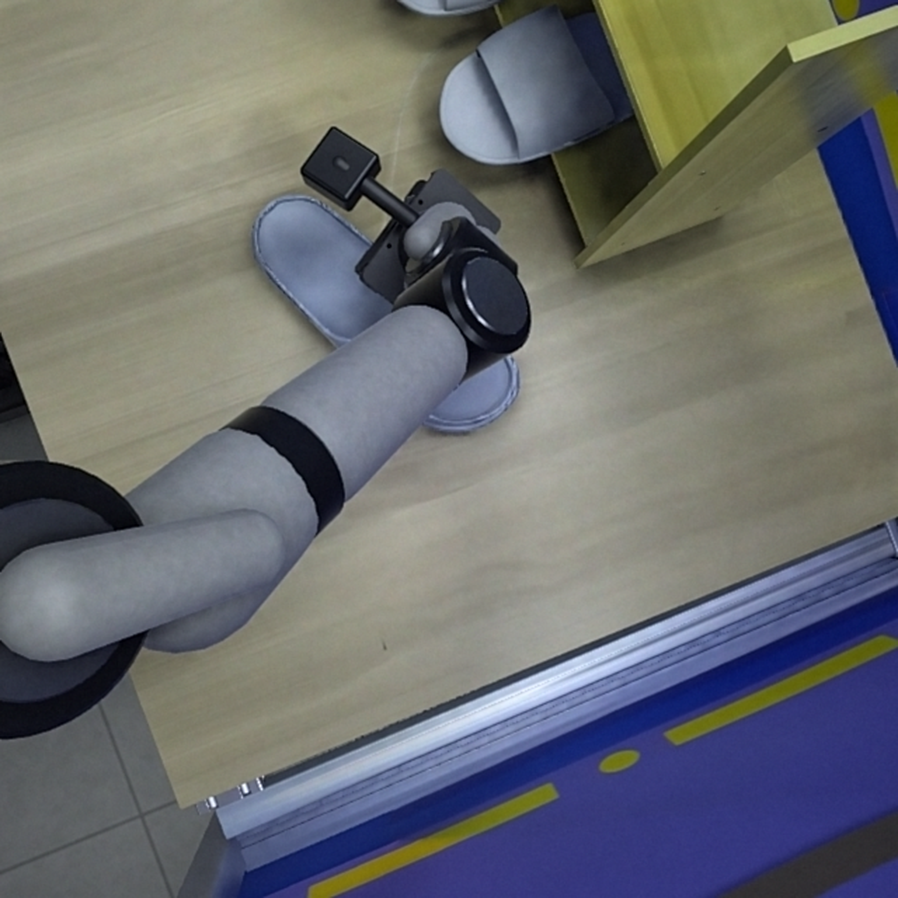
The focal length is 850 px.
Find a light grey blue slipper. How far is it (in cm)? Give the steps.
Position in the image: (531, 107)
Opposite edges: (502, 28), (552, 152)
Size in the image = sqrt((552 - 502)^2 + (152 - 28)^2) = 134 px
Actual size ≈ 10.5 cm
Depth = focal length * actual size / size in the image = 850 * 10.5 / 134 = 66.6 cm
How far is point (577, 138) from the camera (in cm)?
72.3
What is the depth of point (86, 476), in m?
0.28
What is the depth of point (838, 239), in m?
0.82
